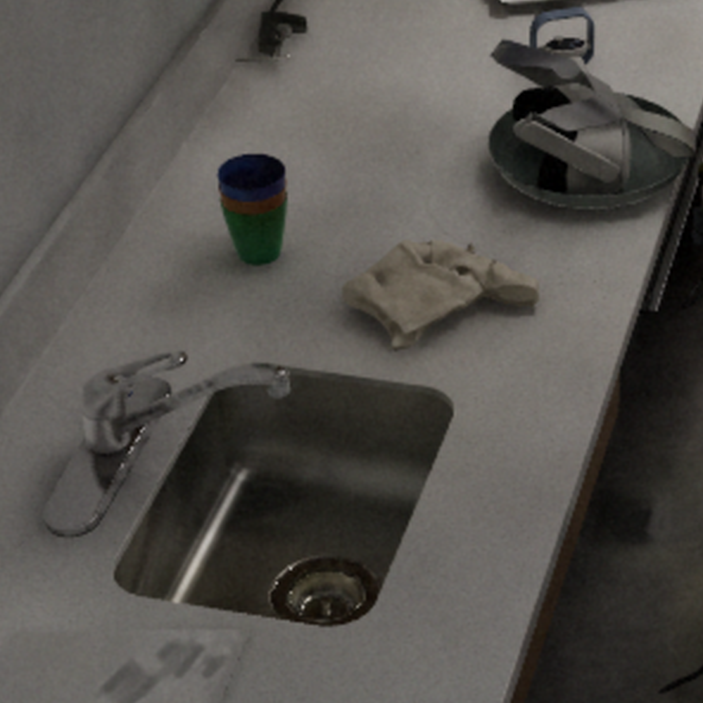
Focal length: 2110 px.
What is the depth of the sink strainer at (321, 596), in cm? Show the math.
Physical size ≈ 8.0 cm
Opposite edges: (287, 596), (363, 596)
Apparent size = 363 − 287 = 76 px
Depth = focal length × physical size / apparent size = 2110 × 8.0 / 76 = 222.1 cm
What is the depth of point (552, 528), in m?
2.108
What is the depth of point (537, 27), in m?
2.746
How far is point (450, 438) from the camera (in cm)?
221.6
